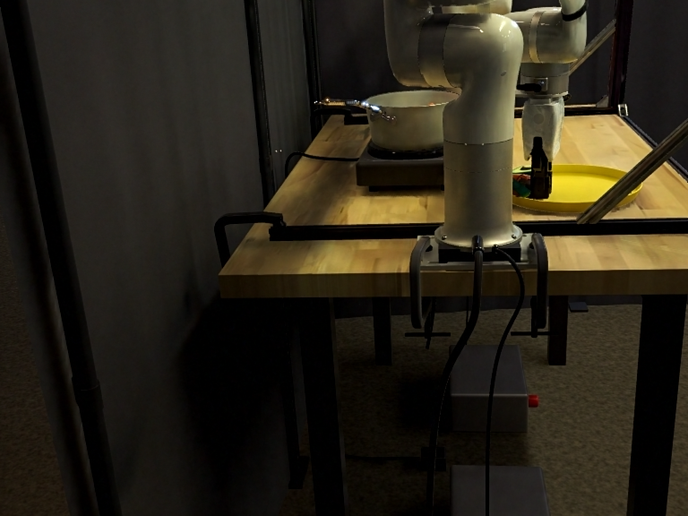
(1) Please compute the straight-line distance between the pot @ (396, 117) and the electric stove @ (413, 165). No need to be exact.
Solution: It comes to 0.1 meters.
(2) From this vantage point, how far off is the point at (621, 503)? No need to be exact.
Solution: 1.8 meters, roughly.
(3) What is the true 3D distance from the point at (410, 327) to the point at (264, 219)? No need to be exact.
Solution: Around 1.5 meters.
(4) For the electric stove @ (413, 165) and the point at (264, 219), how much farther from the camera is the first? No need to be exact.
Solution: It's 0.2 meters deeper.
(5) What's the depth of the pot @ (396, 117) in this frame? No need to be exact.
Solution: Roughly 1.4 meters from the viewpoint.
